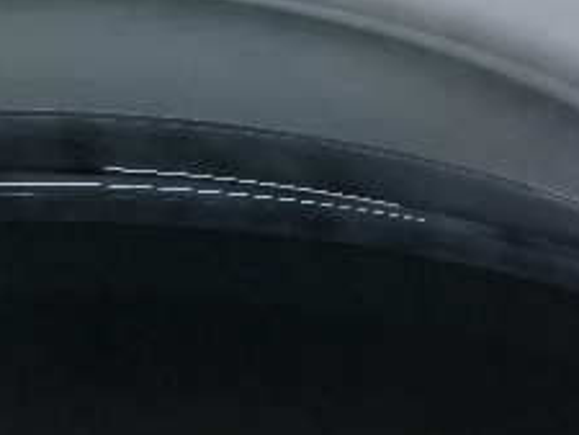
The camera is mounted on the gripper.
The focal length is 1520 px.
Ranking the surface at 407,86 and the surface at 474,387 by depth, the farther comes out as the surface at 407,86.
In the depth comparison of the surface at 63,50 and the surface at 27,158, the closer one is the surface at 27,158.
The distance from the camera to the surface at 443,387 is 19.8 centimeters.
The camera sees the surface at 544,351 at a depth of 19.7 centimeters.
